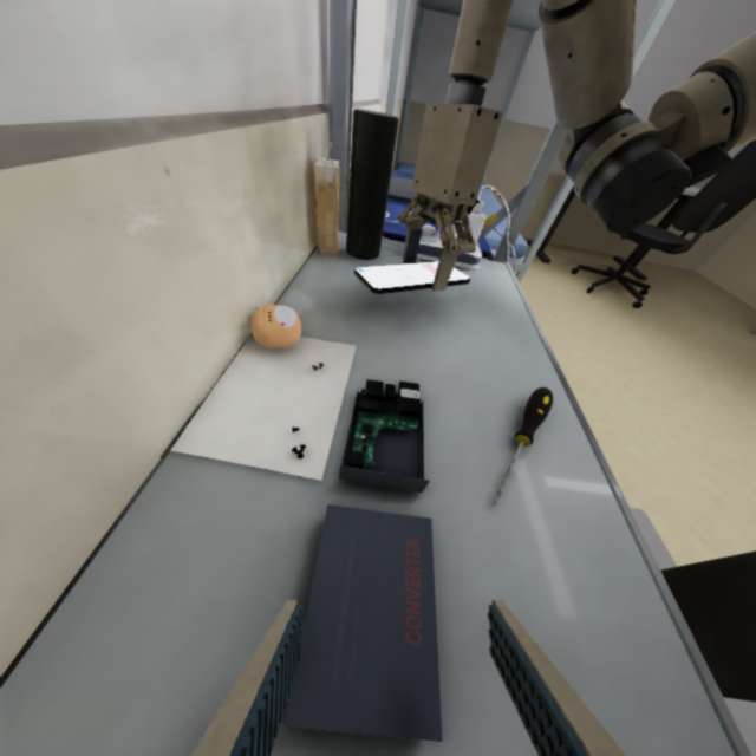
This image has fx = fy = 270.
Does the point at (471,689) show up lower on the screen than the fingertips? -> yes
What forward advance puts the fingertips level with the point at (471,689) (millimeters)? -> roughly 43 millimeters
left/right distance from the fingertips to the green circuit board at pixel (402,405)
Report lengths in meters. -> 0.017 meters to the right
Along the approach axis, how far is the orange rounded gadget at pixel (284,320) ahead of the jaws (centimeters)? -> roughly 15.9 centimeters
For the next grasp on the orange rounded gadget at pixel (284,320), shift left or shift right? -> left
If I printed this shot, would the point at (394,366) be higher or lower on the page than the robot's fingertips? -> higher
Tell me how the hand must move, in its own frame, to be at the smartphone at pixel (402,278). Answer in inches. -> 1.0 inches to the right; 10.8 inches up; 8.7 inches forward
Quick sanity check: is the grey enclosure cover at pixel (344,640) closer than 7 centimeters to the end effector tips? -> yes
